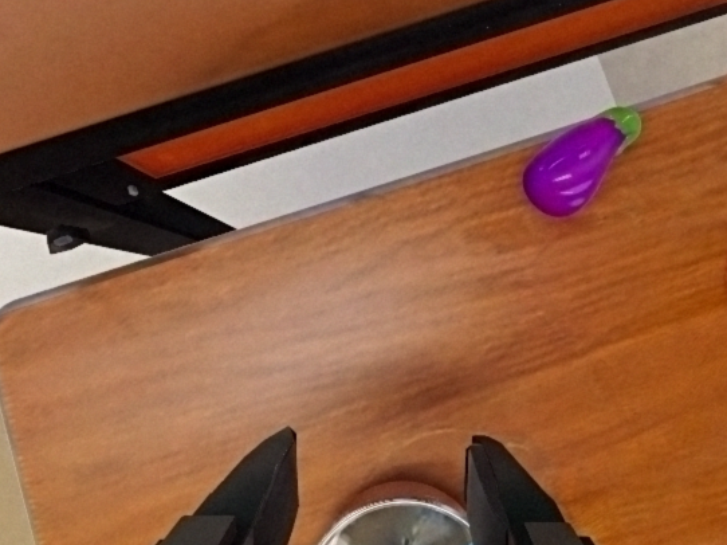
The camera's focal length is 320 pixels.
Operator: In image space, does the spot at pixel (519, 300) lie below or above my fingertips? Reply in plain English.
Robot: The spot at pixel (519, 300) appears above the fingertips in the 2D image.
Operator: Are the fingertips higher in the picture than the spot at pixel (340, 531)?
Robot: Yes.
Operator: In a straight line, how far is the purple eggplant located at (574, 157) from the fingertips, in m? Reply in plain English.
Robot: Straight-line range from the fingertips to the purple eggplant located at (574, 157): 0.171 metres.
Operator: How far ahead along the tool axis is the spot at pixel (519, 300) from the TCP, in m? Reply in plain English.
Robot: In the pointing direction, the distance still to close between the jaws and the spot at pixel (519, 300) is 0.086 metres.
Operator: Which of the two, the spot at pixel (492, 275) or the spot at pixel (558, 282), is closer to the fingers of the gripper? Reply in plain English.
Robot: Of the spot at pixel (492, 275) and the spot at pixel (558, 282), the manipulator's fingertips sit nearer to the spot at pixel (492, 275).
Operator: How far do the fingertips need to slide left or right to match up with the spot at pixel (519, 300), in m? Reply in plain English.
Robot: Taken left-right from the claw, the spot at pixel (519, 300) is located 0.077 metres to the right.
